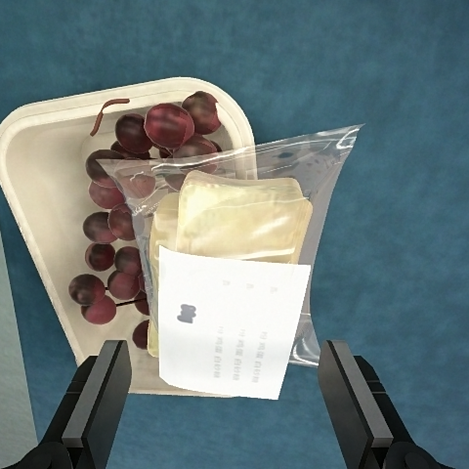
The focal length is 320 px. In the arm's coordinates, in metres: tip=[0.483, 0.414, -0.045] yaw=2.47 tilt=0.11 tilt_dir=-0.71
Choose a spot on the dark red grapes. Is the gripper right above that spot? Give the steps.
Dark red grapes: at (166, 126)
Going straight down, the gripper lands at: (226, 341)
Gap right in the image: about -0.025 m
Gap up in the image: about 0.080 m
Image right, in the arm's axes = (cos(yaw), sin(yaw)) = (cos(2.47), sin(2.47)) = (-0.783, 0.622)
Image up, in the arm's axes = (-sin(yaw), cos(yaw)) = (-0.622, -0.783)
Move = gap right * image right + gap up * image up = -0.025 * (-0.783, 0.622) + 0.080 * (-0.622, -0.783) = (-0.030, -0.078) m
Goal = tip + move = (0.483, 0.414) + (-0.030, -0.078) = (0.453, 0.336) m
Length of the move = sqrt((-0.030)^2 + (-0.078)^2) = 0.084 m
Lined up (within 0.02 m)? 0.084 >= 0.02, so no
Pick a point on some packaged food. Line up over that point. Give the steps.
Packaged food: at (240, 239)
Going straight down, the gripper lands at: (226, 341)
Gap right in the image: about 0.005 m
Gap up in the image: about 0.046 m
Image right, in the arm's axes = (cos(yaw), sin(yaw)) = (cos(2.47), sin(2.47)) = (-0.783, 0.622)
Image up, in the arm's axes = (-sin(yaw), cos(yaw)) = (-0.622, -0.783)
Move = gap right * image right + gap up * image up = 0.005 * (-0.783, 0.622) + 0.046 * (-0.622, -0.783) = (-0.033, -0.033) m
Goal = tip + move = (0.483, 0.414) + (-0.033, -0.033) = (0.450, 0.381) m
Length of the move = sqrt((-0.033)^2 + (-0.033)^2) = 0.047 m
Lined up already (within 0.02 m)? 0.047 >= 0.02, so no
